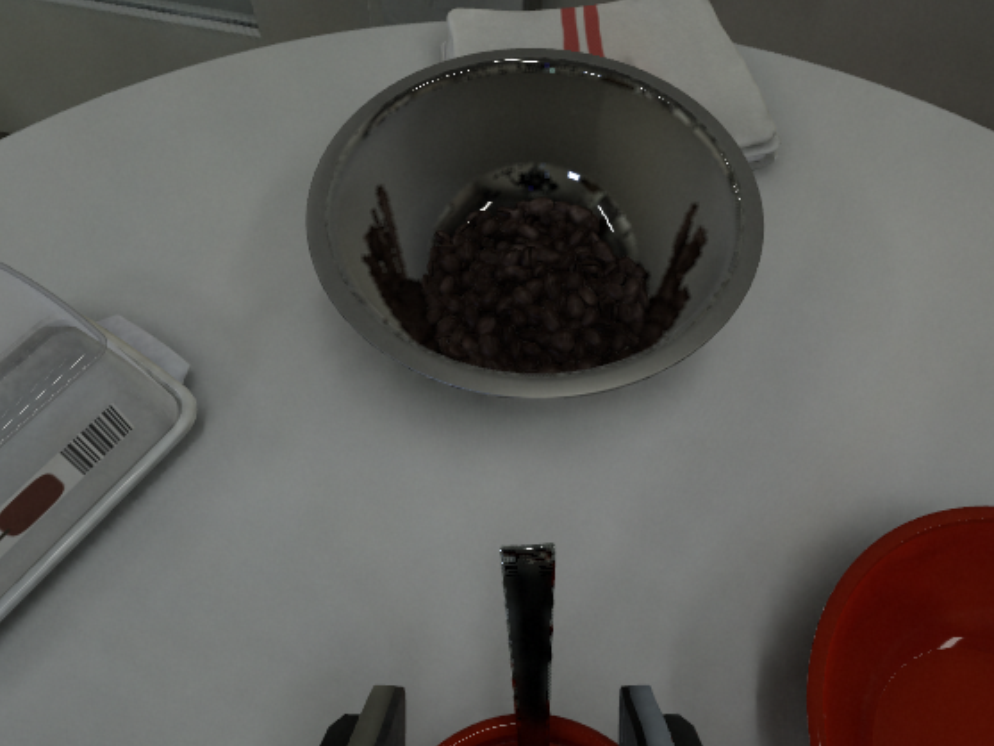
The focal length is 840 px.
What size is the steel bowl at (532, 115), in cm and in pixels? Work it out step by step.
Physical size ≈ 19.8 cm
Edges: (305, 223), (763, 223)
Size in pixels = 763 - 305 = 458 px
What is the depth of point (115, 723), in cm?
32.2
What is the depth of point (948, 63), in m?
1.24
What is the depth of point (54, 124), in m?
0.50
